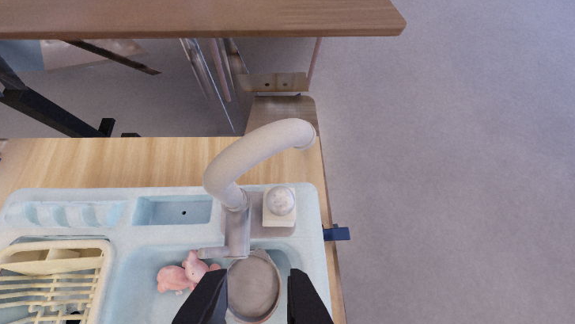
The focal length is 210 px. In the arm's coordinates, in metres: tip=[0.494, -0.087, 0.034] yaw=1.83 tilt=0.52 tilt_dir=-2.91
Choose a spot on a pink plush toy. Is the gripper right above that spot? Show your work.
Pink plush toy: at (169, 277)
Going straight down, the gripper lands at: (262, 265)
Gap right in the picture ≈ -0.117 m
Gap up in the picture ≈ -0.016 m
Picture right, in the arm's axes = (cos(yaw), sin(yaw)) = (cos(1.83), sin(1.83)) = (-0.256, 0.967)
Picture up, in the arm's axes = (-sin(yaw), cos(yaw)) = (-0.967, -0.256)
Move = gap right · picture right + gap up · picture up = -0.117 · (-0.256, 0.967) + (-0.016) · (-0.967, -0.256) = (0.045, -0.109) m
Target = tip + move = (0.494, -0.087) + (0.045, -0.109) = (0.539, -0.196) m
Distance to move = √(0.045² + (-0.109)²) = 0.118 m
Lined up (within 0.02 m)? 0.118 ≥ 0.02, so no
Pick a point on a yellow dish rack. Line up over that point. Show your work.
Yellow dish rack: at (35, 266)
Going straight down, the gripper lands at: (262, 265)
Gap right in the picture ≈ -0.255 m
Gap up in the picture ≈ 0.000 m
Picture right, in the arm's axes = (cos(yaw), sin(yaw)) = (cos(1.83), sin(1.83)) = (-0.256, 0.967)
Picture up, in the arm's axes = (-sin(yaw), cos(yaw)) = (-0.967, -0.256)
Move = gap right · picture right + gap up · picture up = -0.255 · (-0.256, 0.967) + 0.000 · (-0.967, -0.256) = (0.065, -0.247) m
Target = tip + move = (0.494, -0.087) + (0.065, -0.247) = (0.559, -0.334) m
Distance to move = √(0.065² + (-0.247)²) = 0.255 m
Already lined up (within 0.02 m)? 0.255 ≥ 0.02, so no
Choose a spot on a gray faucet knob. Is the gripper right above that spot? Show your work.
Gray faucet knob: at (225, 250)
Going straight down, the gripper lands at: (262, 265)
Gap right in the picture ≈ -0.032 m
Gap up in the picture ≈ 0.019 m
Picture right, in the arm's axes = (cos(yaw), sin(yaw)) = (cos(1.83), sin(1.83)) = (-0.256, 0.967)
Picture up, in the arm's axes = (-sin(yaw), cos(yaw)) = (-0.967, -0.256)
Move = gap right · picture right + gap up · picture up = -0.032 · (-0.256, 0.967) + 0.019 · (-0.967, -0.256) = (-0.010, -0.036) m
Target = tip + move = (0.494, -0.087) + (-0.010, -0.036) = (0.484, -0.123) m
Distance to move = √((-0.010)² + (-0.036)²) = 0.037 m
Lined up (within 0.02 m)? 0.037 ≥ 0.02, so no
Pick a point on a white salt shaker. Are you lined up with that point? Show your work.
White salt shaker: at (274, 204)
Going straight down, the gripper lands at: (262, 265)
Gap right in the picture ≈ 0.011 m
Gap up in the picture ≈ 0.055 m
Picture right, in the arm's axes = (cos(yaw), sin(yaw)) = (cos(1.83), sin(1.83)) = (-0.256, 0.967)
Picture up, in the arm's axes = (-sin(yaw), cos(yaw)) = (-0.967, -0.256)
Move = gap right · picture right + gap up · picture up = 0.011 · (-0.256, 0.967) + 0.055 · (-0.967, -0.256) = (-0.056, -0.003) m
Target = tip + move = (0.494, -0.087) + (-0.056, -0.003) = (0.438, -0.090) m
Distance to move = √((-0.056)² + (-0.003)²) = 0.056 m
Lined up (within 0.02 m)? 0.056 ≥ 0.02, so no
